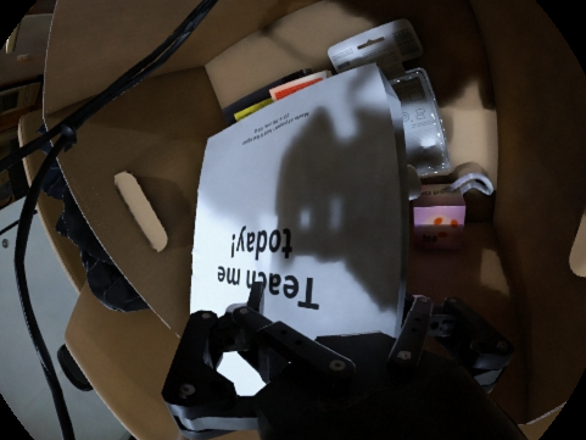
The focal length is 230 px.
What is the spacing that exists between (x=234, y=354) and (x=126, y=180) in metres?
0.215

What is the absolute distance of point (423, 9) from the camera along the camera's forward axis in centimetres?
14.0

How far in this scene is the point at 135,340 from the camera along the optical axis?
0.295m

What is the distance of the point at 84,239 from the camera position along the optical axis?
0.248 meters

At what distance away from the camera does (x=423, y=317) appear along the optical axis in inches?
3.45

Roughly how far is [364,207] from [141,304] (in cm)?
37.1

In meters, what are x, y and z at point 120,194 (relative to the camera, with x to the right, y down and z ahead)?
(-0.194, -0.029, 0.206)

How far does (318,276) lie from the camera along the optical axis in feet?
0.463

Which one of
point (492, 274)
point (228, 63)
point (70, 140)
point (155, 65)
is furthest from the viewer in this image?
point (228, 63)

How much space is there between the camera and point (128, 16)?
8.5 centimetres

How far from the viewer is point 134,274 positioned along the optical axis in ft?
0.696

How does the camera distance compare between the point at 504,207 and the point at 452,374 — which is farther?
the point at 504,207

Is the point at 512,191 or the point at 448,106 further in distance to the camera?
the point at 448,106

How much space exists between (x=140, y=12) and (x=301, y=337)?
0.225 metres

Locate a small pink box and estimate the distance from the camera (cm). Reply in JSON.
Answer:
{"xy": [445, 211], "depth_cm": 21.1}

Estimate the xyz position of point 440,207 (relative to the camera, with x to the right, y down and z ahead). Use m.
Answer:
(0.158, -0.013, 0.212)

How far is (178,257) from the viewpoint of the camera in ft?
0.875

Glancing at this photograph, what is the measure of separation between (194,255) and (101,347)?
356mm
